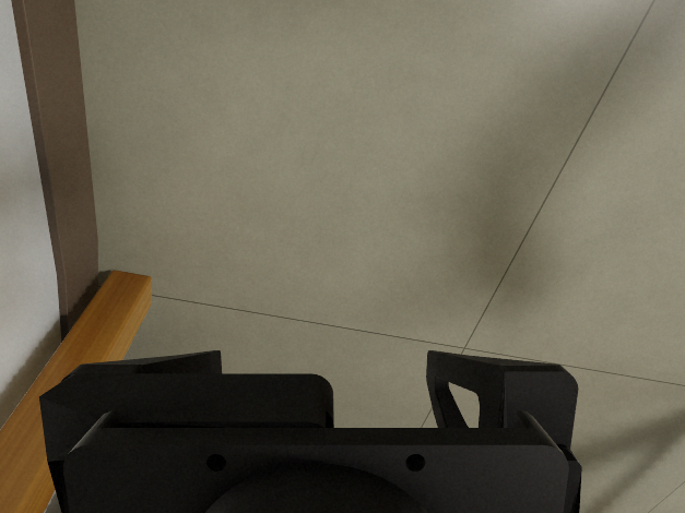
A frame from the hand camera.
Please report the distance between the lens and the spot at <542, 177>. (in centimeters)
About 56.6 centimeters from the camera.
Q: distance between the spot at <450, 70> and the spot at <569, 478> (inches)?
About 18.2 inches apart.
